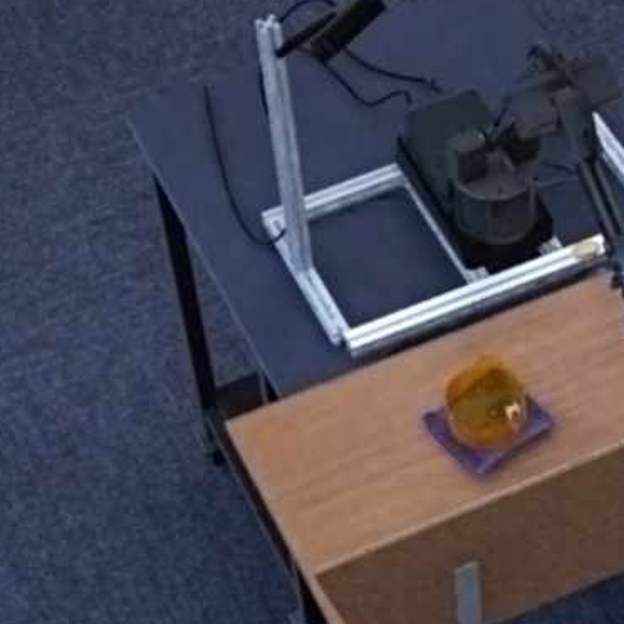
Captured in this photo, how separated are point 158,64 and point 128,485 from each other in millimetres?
870

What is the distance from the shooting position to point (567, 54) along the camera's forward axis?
12.429ft

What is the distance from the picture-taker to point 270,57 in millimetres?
2323

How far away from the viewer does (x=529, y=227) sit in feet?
8.311

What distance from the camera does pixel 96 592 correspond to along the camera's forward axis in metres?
3.173

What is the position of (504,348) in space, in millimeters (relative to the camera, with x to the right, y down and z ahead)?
(205, 38, 2468)

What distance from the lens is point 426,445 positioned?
7.846 ft

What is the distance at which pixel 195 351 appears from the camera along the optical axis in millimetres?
3087

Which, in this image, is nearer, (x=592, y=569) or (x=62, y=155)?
(x=592, y=569)

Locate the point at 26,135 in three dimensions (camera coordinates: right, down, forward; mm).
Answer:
(-463, -286, 3779)

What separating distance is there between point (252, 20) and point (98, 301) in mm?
649

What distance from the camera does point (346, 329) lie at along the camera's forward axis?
2.502m

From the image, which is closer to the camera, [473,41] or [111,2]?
[473,41]

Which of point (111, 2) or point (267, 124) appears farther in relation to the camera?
point (111, 2)

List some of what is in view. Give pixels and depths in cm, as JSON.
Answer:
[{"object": "purple folded towel", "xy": [478, 458], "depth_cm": 235.9}, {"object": "transparent orange container", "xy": [492, 388], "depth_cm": 240.8}]

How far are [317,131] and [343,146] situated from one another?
0.040 m

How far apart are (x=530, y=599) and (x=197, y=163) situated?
73.4cm

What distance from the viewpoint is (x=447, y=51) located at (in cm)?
280.5
